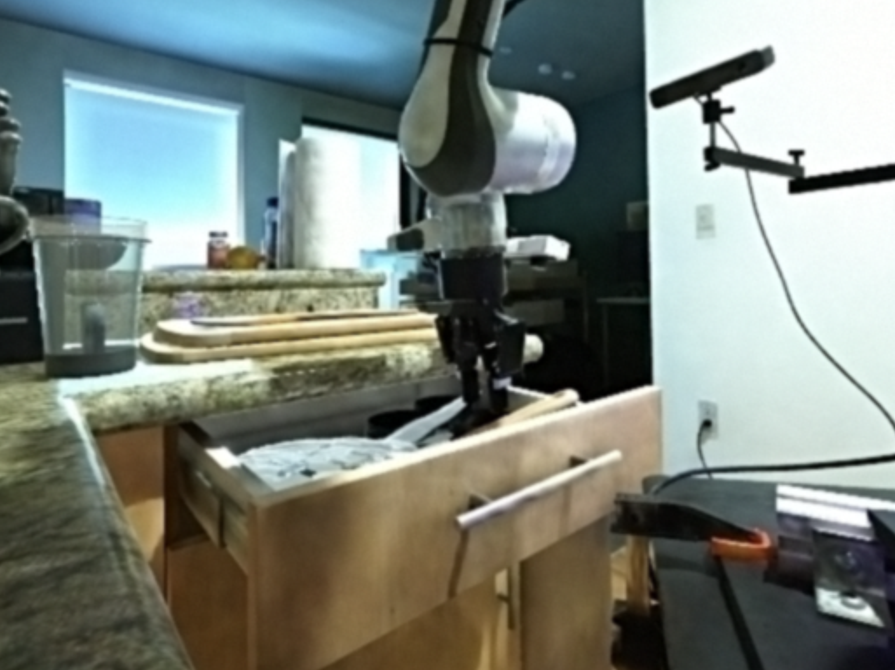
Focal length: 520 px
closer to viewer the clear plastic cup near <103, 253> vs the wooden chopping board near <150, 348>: the clear plastic cup
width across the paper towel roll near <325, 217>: 16.7 centimetres
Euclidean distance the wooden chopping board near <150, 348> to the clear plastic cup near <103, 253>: 14.8 centimetres
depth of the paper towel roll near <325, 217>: 106.8 centimetres
